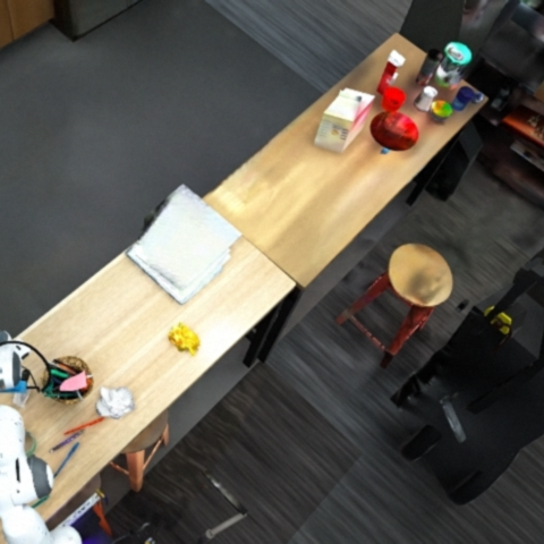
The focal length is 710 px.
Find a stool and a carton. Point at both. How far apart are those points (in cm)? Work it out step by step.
Stool: pixel (408, 280), depth ≈ 336.7 cm
Carton: pixel (350, 108), depth ≈ 311.1 cm
Difference across the image ≈ 82.7 cm
Depth difference = 336.7 - 311.1 = 25.6 cm
Distance = √(difference across the image² + depth difference²) = √(82.7² + 25.6²) = 86.6 cm
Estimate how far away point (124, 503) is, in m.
3.394
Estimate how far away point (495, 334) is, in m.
2.420
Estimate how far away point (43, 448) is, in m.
2.518
